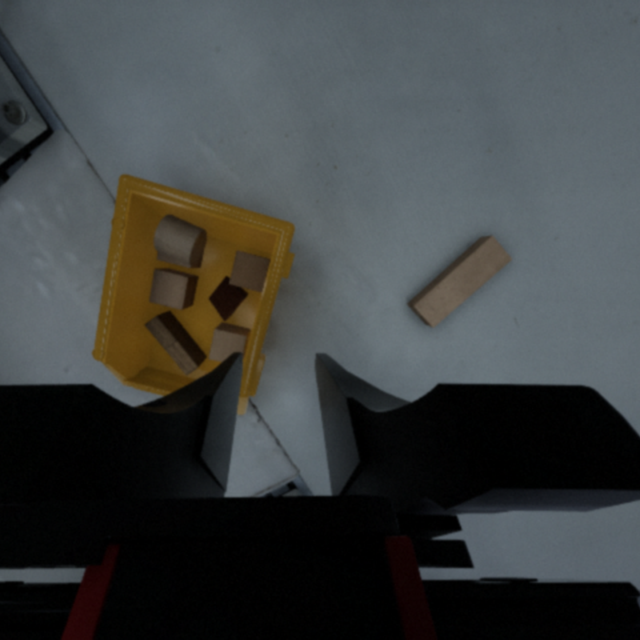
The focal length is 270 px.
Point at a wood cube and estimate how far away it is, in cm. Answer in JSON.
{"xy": [175, 286], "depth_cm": 23.3}
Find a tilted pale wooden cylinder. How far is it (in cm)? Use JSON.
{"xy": [171, 230], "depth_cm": 19.6}
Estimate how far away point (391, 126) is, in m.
0.235
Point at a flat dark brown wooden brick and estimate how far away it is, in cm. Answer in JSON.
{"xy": [187, 356], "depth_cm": 24.6}
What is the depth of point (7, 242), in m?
0.259
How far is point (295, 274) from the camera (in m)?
0.263
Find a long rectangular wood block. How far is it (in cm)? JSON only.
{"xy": [460, 288], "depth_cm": 24.7}
